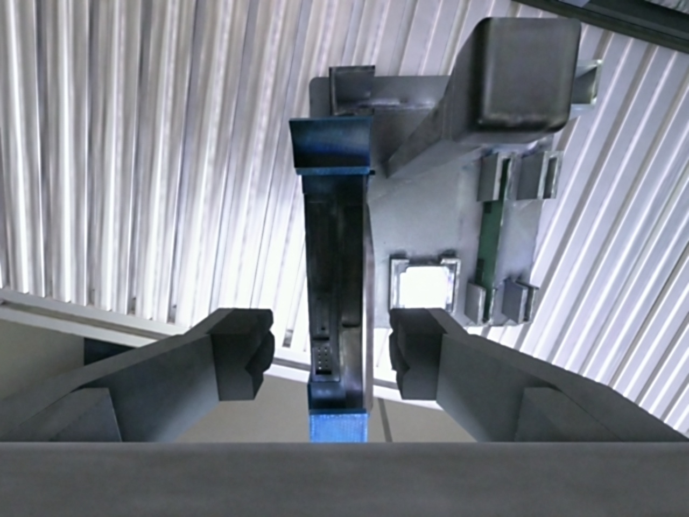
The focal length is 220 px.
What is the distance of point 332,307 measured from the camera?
0.06 m

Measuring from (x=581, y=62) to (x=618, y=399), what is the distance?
0.718 feet

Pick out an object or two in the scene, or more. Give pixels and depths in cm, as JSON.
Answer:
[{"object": "green memory module", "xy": [487, 230], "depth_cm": 19.2}, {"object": "drive caddy", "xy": [338, 366], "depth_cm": 6.5}]

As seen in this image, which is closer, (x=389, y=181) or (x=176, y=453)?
(x=176, y=453)

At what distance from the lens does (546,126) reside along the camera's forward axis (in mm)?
60

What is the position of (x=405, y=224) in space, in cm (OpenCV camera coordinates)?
(5.6, -3.1, 20.2)

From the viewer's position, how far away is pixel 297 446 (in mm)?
18

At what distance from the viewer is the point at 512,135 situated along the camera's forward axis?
0.210 ft

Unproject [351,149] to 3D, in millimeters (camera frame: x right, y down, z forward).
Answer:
(2, -23, 47)

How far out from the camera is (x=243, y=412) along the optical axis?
4.020ft

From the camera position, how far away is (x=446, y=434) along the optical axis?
4.145ft

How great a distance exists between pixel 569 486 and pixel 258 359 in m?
0.06

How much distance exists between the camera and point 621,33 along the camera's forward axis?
6.94 inches

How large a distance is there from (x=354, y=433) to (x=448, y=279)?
0.17 m

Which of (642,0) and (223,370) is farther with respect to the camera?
(642,0)

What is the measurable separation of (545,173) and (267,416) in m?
1.53

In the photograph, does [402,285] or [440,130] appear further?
[402,285]

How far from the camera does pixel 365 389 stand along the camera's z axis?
0.07 meters
